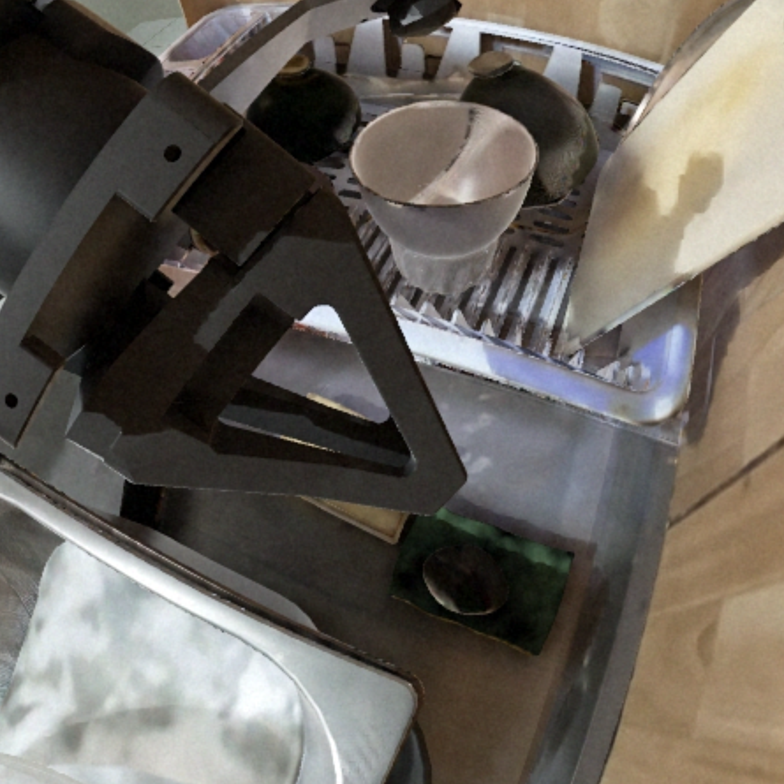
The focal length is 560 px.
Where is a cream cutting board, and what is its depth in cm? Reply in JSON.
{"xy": [735, 118], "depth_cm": 21.4}
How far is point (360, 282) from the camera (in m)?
0.097
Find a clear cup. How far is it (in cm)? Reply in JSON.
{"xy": [414, 268], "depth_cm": 35.9}
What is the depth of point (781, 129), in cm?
17.6
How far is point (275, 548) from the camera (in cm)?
35.1
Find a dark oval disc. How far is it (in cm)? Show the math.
Location: (460, 573)
Endpoints: (436, 551), (494, 609)
Span in pixels = sqrt((494 - 436)^2 + (609 - 551)^2) = 82 px
True span ≈ 4.6 cm
Distance from the camera = focal length * true span / span in pixels = 560 * 4.6 / 82 = 31.4 cm
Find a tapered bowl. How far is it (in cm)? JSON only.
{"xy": [388, 173], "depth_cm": 34.6}
